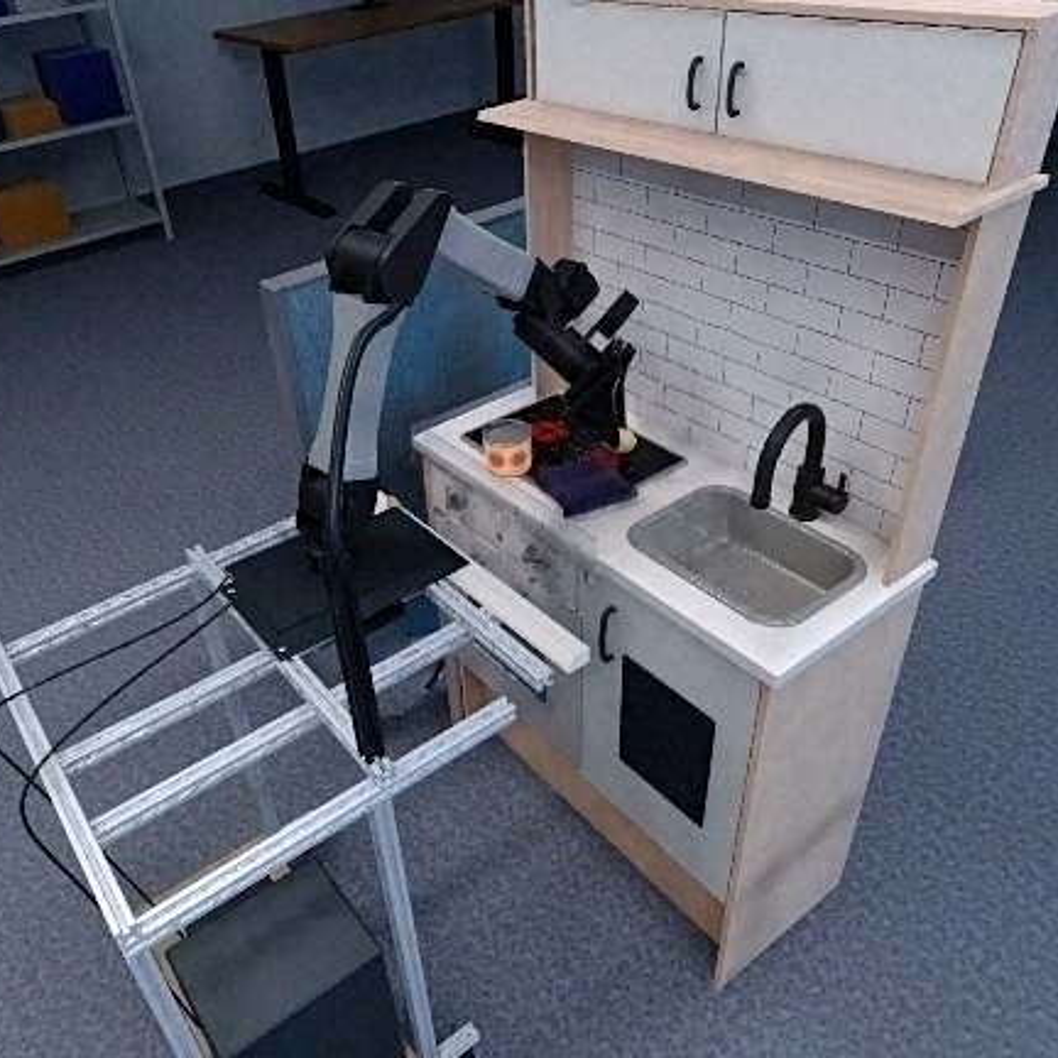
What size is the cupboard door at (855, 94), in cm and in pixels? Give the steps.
Actual span: about 26.8 cm
Opposite edges: (720, 84), (1006, 107)
Span in pixels = sqrt((1006 - 720)^2 + (107 - 84)^2) = 287 px
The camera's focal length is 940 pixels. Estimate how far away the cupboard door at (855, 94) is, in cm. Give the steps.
Distance from the camera = focal length * actual span / span in pixels = 940 * 26.8 / 287 = 87.8 cm
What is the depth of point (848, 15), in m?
0.814
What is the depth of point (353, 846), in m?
1.547
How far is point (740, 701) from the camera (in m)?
1.002
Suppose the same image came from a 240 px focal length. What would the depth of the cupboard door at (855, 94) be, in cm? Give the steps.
Distance from the camera = focal length * actual span / span in pixels = 240 * 26.8 / 287 = 22.4 cm
